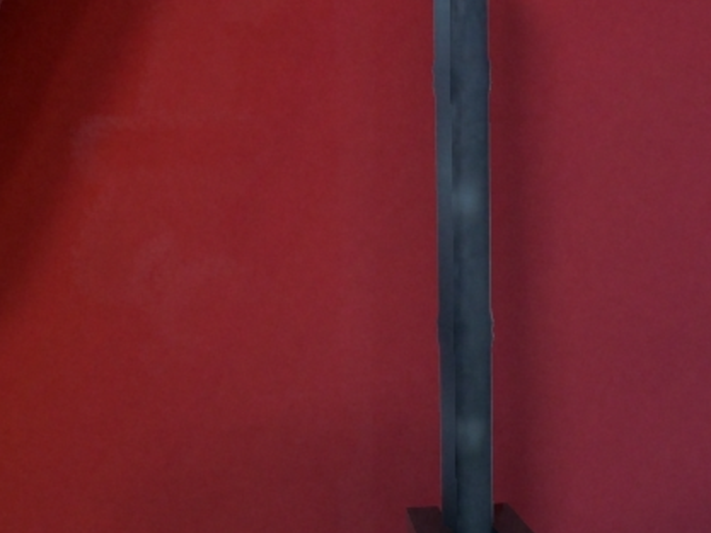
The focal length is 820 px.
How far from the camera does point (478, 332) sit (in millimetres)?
171

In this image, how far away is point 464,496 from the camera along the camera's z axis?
17.5 cm

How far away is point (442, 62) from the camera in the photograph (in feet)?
0.548

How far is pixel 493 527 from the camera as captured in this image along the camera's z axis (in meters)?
0.178

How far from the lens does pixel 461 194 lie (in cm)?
16.8

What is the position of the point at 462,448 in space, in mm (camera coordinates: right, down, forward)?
(22, 38, 174)

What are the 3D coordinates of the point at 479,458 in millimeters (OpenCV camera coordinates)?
(26, 40, 175)

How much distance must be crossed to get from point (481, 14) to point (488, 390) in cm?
7.7

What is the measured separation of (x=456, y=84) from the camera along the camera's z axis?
16.6 centimetres

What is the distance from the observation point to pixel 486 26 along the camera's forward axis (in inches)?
6.58

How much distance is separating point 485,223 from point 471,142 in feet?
0.055

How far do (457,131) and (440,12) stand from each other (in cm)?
2.4

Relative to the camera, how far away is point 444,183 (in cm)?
17.0

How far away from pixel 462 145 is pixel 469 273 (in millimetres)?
26

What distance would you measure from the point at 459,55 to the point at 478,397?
0.229ft

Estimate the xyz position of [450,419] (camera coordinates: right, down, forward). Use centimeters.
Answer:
(2.0, 3.2, 17.5)

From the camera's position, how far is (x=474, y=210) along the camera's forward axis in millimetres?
169
